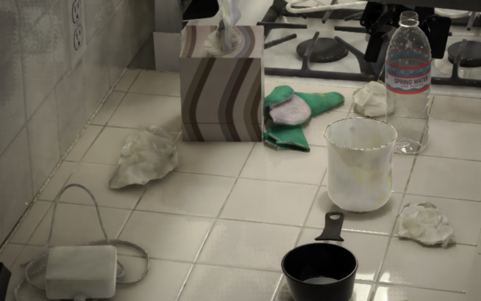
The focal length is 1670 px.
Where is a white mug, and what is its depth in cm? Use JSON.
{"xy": [357, 148], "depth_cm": 216.0}
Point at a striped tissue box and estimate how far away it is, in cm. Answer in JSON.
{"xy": [225, 83], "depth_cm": 227.3}
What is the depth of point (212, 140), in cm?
231.5
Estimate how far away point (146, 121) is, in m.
2.38
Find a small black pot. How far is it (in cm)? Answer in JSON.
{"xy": [325, 268], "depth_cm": 199.3}
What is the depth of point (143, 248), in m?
2.07
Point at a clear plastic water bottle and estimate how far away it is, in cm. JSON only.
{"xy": [411, 134], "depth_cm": 225.2}
